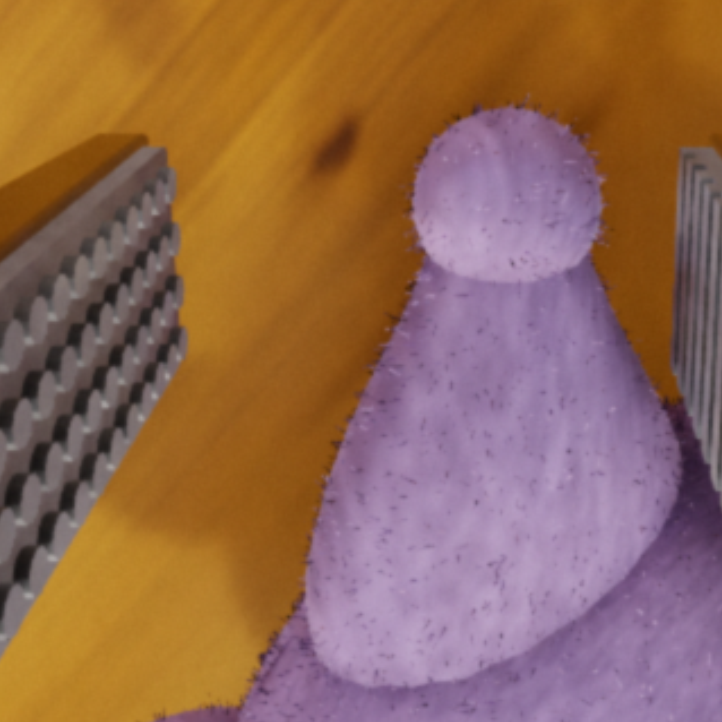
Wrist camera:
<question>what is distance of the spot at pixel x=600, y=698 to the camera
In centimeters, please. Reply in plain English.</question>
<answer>In camera coordinates, the spot at pixel x=600, y=698 has a depth of 10 cm.</answer>
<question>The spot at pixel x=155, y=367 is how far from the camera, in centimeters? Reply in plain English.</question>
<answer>Seen from the camera, the spot at pixel x=155, y=367 lies at a depth of 10 cm.</answer>
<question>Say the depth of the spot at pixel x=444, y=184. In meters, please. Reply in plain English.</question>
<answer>The camera sees the spot at pixel x=444, y=184 at a depth of 0.10 m.</answer>
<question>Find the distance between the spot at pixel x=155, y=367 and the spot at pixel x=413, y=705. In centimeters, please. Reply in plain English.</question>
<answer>Straight-line distance, the spot at pixel x=155, y=367 to the spot at pixel x=413, y=705: 4 cm.</answer>
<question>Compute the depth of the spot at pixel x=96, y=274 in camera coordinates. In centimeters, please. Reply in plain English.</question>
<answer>The camera is separated from the spot at pixel x=96, y=274 by 9 cm.</answer>
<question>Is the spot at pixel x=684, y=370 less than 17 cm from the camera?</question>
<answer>yes</answer>
